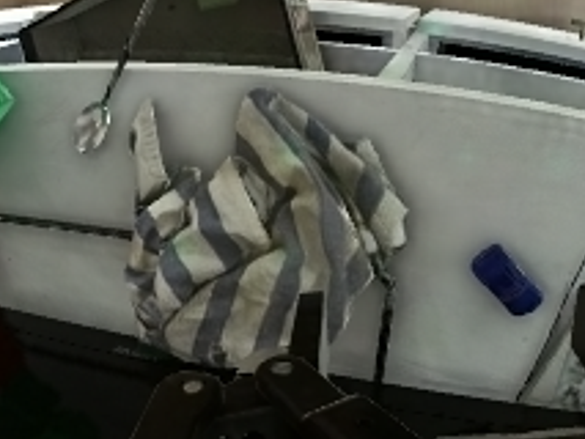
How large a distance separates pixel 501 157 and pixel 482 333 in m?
0.166

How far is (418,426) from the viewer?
1.450ft

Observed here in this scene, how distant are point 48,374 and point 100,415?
0.274ft

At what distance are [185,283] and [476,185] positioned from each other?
243mm

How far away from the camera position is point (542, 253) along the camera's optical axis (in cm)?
43.7

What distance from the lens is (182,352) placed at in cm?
49.4

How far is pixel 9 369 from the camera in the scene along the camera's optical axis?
1.653 feet

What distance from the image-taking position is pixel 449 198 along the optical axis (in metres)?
0.442

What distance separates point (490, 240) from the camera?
0.446 meters

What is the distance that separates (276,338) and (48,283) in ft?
1.002

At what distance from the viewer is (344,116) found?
43.9 centimetres

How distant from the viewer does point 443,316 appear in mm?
488

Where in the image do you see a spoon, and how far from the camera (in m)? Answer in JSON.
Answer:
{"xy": [89, 138], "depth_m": 0.505}

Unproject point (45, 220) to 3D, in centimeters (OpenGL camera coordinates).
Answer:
(-25.6, 0.4, -55.8)

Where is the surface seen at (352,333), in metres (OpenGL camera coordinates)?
(0.056, -0.106, -0.522)

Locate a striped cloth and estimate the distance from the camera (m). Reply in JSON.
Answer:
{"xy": [226, 270], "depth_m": 0.451}
